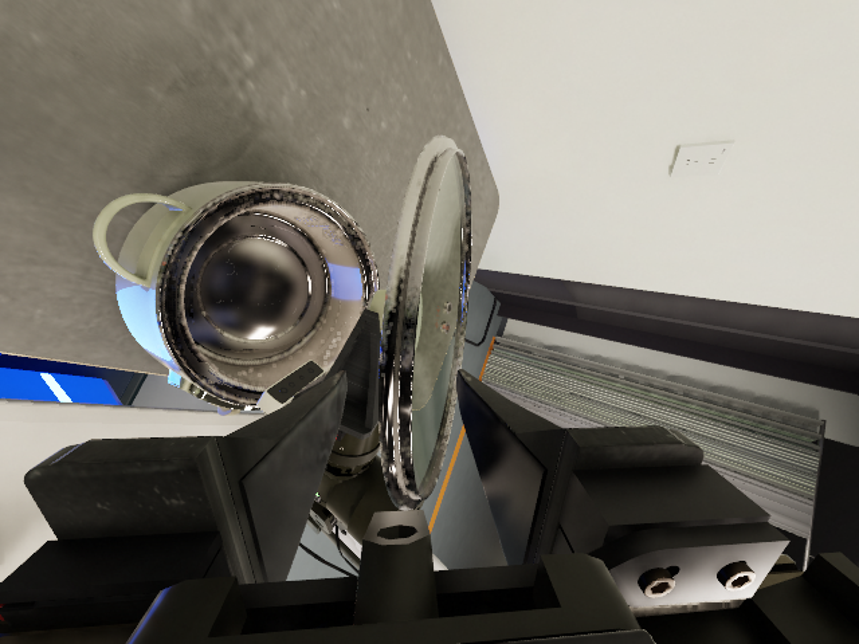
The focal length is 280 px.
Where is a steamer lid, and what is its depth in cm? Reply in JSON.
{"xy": [431, 213], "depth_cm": 10.9}
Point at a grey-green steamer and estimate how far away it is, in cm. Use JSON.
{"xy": [193, 294], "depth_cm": 29.9}
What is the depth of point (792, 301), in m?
0.951
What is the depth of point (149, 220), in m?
0.249
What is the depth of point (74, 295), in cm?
26.5
